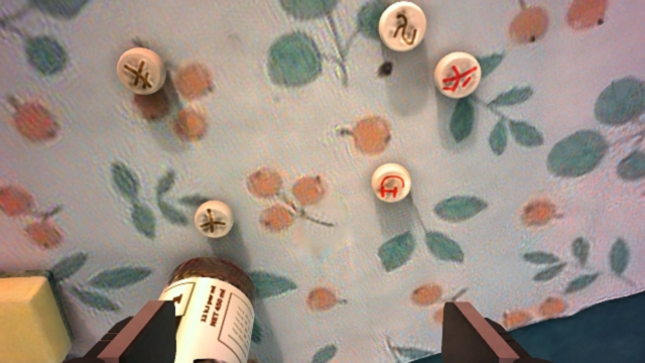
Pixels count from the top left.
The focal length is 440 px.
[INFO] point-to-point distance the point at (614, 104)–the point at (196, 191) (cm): 25.6
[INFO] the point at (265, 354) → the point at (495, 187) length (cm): 22.0
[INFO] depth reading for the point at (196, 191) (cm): 27.9
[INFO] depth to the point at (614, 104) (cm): 25.4
